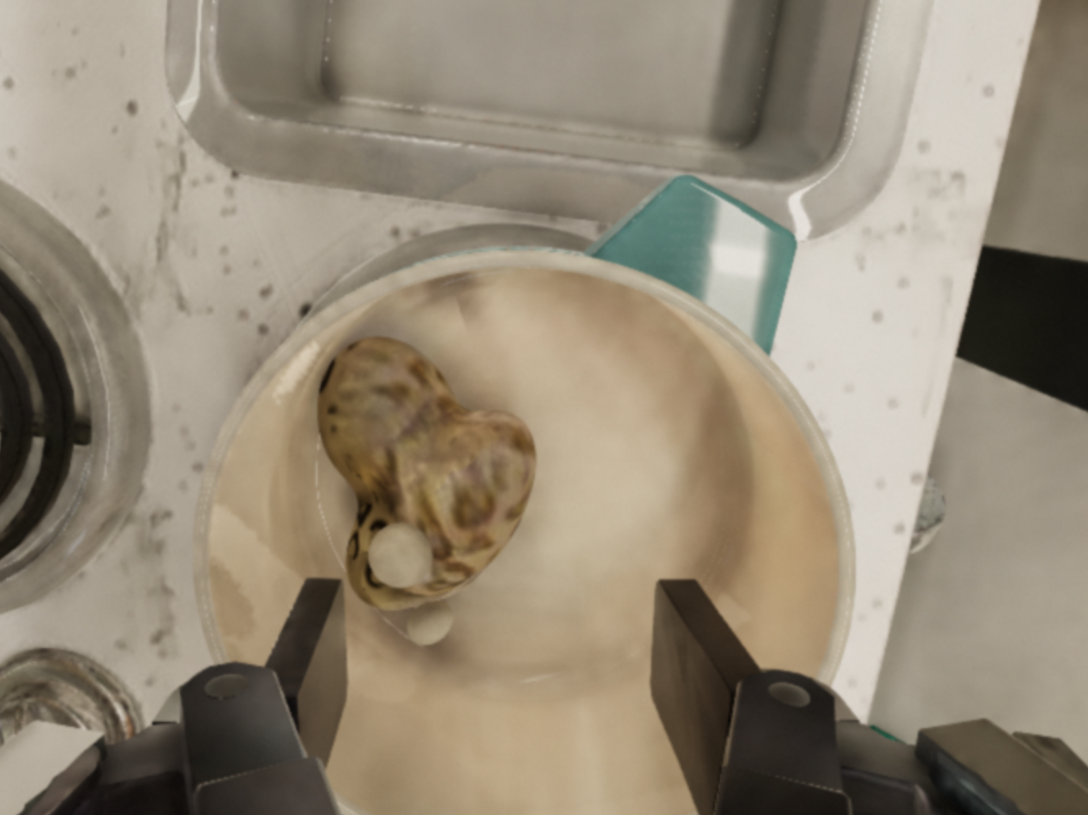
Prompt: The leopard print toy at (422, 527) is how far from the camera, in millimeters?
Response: 186 mm.

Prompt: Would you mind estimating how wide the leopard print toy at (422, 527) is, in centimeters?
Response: 4.9 cm.

